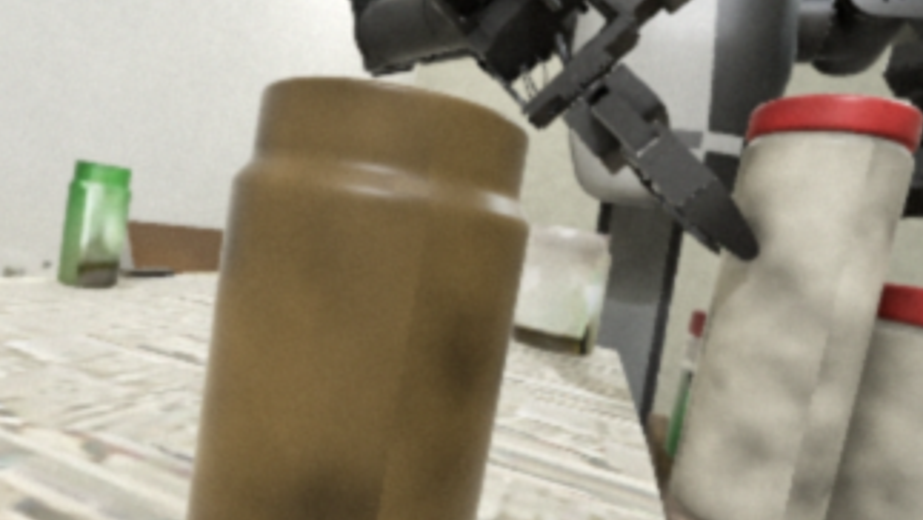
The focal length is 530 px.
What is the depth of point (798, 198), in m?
0.314
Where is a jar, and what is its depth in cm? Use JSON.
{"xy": [838, 164], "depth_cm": 30.4}
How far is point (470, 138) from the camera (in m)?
0.126
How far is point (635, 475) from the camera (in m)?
0.300
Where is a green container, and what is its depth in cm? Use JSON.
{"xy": [95, 207], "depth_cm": 55.8}
